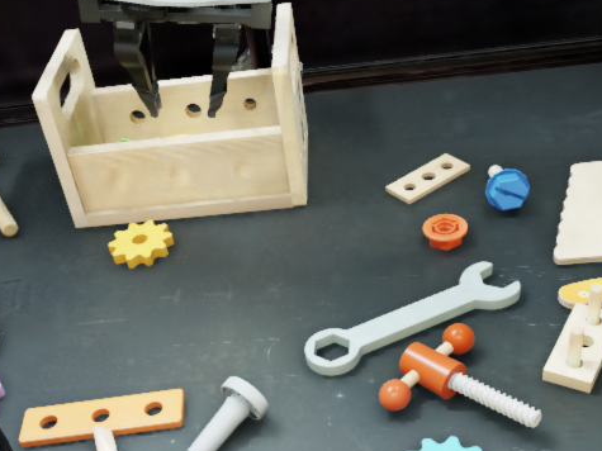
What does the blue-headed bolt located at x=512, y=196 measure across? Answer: roughly 1.3 inches
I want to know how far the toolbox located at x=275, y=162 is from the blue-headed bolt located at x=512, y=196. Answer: roughly 7.6 inches
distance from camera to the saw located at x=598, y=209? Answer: roughly 26.4 inches
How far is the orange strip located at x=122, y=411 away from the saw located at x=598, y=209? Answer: roughly 15.5 inches
